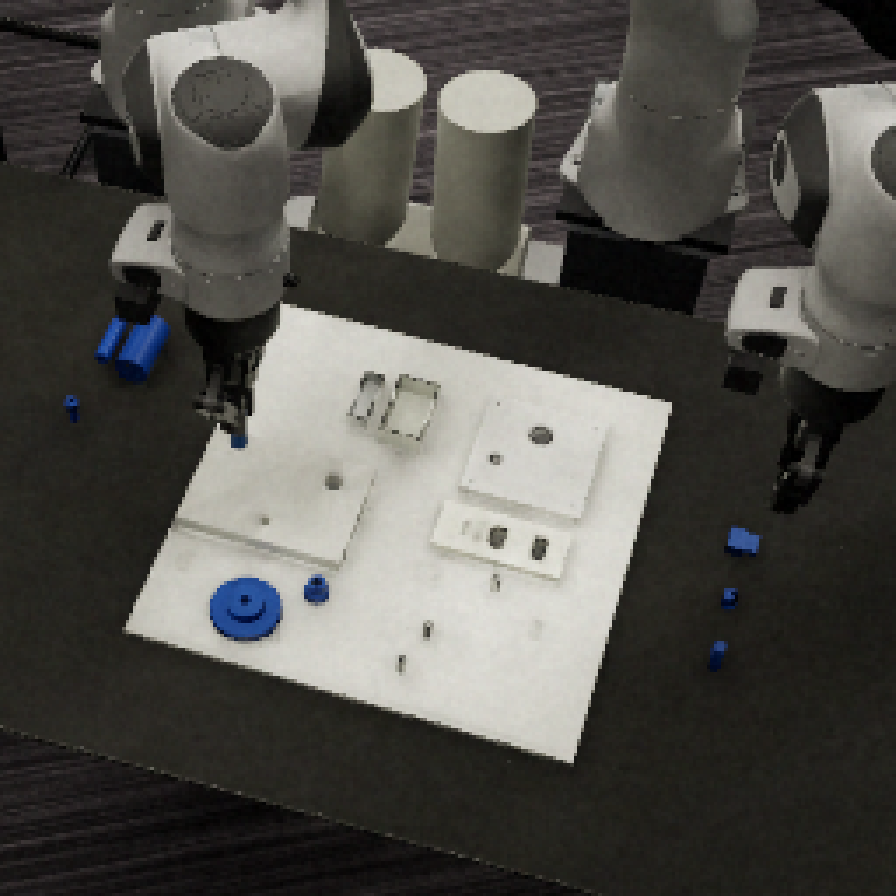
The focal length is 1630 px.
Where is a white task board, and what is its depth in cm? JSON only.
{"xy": [425, 561], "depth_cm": 139.4}
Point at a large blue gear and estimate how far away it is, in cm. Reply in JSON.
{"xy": [250, 617], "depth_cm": 134.4}
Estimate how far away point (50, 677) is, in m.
1.342
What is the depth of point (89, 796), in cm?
210.5
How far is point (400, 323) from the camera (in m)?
1.541
